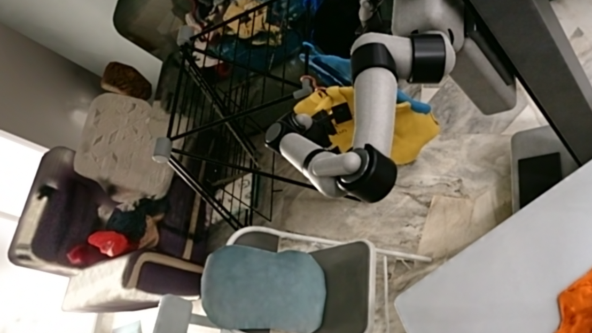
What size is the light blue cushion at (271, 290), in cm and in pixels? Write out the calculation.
Real span ≈ 46.1 cm
Endpoints: (201, 285), (325, 294)
Apparent span = √((325 − 201)² + (294 − 285)²) = 124 px
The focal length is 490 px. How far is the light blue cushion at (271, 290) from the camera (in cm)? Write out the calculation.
Depth = focal length × real span / apparent span = 490 × 46.1 / 124 = 182.2 cm
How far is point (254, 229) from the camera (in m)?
1.860
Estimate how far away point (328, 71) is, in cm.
215.0
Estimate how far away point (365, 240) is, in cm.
184.6
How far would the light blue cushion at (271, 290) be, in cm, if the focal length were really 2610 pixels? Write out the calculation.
Depth = focal length × real span / apparent span = 2610 × 46.1 / 124 = 970.3 cm
